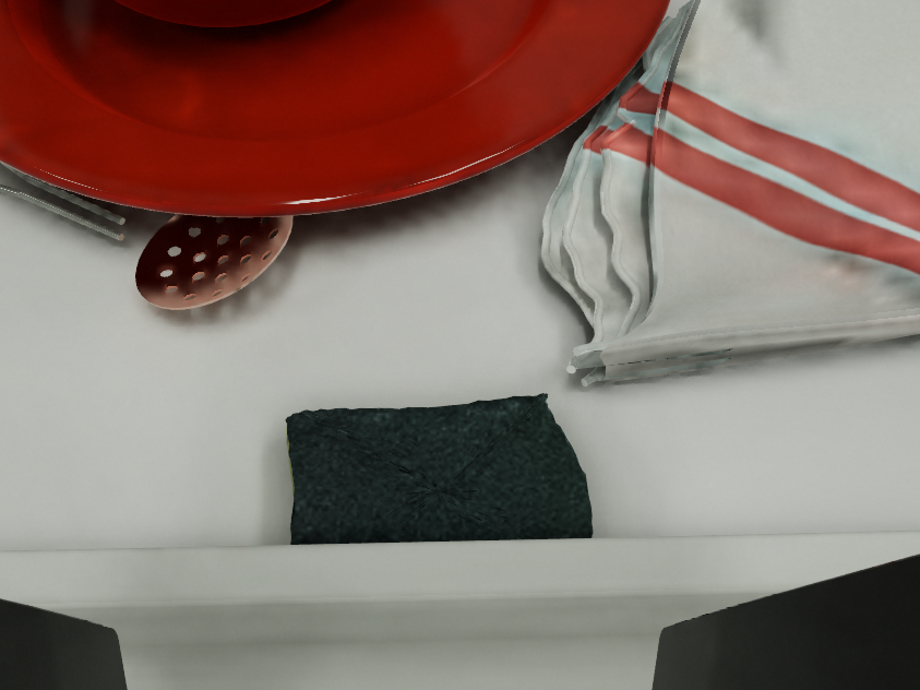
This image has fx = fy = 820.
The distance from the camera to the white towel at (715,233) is 19.7 cm.
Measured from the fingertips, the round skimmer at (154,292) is 16.4 cm away.
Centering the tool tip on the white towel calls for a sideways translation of 7.5 cm right.
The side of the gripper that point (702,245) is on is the right.
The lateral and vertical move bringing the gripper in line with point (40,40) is 11.9 cm left and 6.9 cm up.
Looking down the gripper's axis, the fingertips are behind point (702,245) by 12.7 cm.
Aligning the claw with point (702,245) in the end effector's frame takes 7.2 cm right and 2.1 cm up.
